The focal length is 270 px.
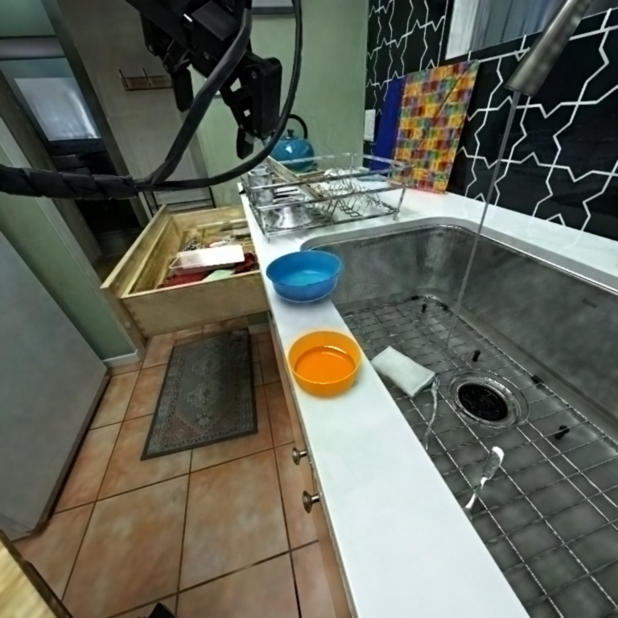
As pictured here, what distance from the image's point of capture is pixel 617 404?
0.421 m

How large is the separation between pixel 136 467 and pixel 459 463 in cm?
127.7

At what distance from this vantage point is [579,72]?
49.1cm

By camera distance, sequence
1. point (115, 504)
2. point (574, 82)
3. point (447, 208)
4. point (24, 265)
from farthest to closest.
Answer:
point (24, 265) > point (115, 504) > point (447, 208) > point (574, 82)

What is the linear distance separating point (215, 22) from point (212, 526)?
1.259 m

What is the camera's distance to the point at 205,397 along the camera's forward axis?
4.548ft

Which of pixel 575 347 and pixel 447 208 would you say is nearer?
pixel 575 347

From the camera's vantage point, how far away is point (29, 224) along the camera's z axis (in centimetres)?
115.1

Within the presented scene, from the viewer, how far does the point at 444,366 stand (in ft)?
1.947

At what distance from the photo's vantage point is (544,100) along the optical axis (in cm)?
55.3

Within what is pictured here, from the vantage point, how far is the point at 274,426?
4.043 ft

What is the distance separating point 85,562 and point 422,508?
1.297 metres

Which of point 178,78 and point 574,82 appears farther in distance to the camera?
point 574,82

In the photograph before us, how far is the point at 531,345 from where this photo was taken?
0.538m

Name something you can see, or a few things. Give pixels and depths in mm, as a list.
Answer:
- colourful checkered board (435, 143): 808 mm
- sink bottom grid (562, 429): 435 mm
- orange bowl (315, 365): 286 mm
- silver dish rack (254, 205): 559 mm
- blue bowl (292, 273): 465 mm

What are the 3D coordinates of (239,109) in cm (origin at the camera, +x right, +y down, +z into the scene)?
(-6.8, -19.5, 26.0)

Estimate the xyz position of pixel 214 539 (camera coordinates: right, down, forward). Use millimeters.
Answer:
(-325, 792, 912)

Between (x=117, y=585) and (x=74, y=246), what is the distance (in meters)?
1.367
